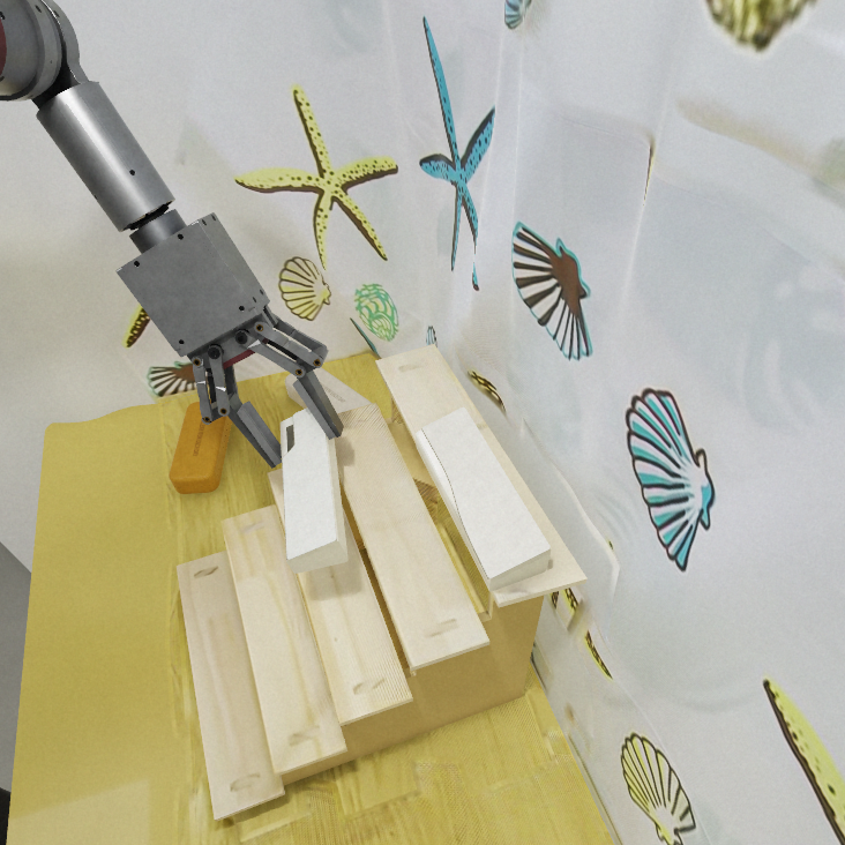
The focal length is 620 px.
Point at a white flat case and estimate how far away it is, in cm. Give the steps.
Pixel: (306, 443)
Opposite edges: (282, 492), (339, 486)
Span in the image = √((339 - 282)² + (492 - 486)²) = 57 px
True span ≈ 4.9 cm
Distance from the camera = focal length · true span / span in the image = 620 · 4.9 / 57 = 53.3 cm
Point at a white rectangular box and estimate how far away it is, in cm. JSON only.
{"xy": [524, 551], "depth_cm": 45.7}
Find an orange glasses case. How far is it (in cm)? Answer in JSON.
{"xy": [193, 446], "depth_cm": 92.2}
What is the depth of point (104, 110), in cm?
43.9
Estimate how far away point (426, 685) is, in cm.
58.4
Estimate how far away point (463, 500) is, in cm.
49.6
